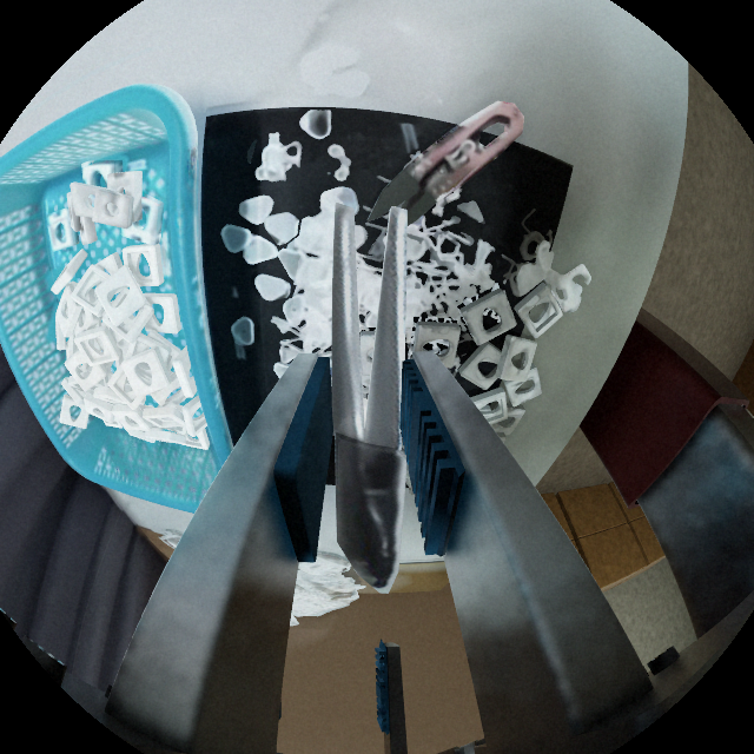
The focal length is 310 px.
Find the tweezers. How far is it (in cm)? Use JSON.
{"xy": [369, 487], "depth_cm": 9.1}
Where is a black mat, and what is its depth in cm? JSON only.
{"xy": [395, 145], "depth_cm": 12.5}
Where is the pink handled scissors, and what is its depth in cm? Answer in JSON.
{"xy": [430, 187], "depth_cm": 13.4}
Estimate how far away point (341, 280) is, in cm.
7.0
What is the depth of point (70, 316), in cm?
13.1
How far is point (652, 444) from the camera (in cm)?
18.2
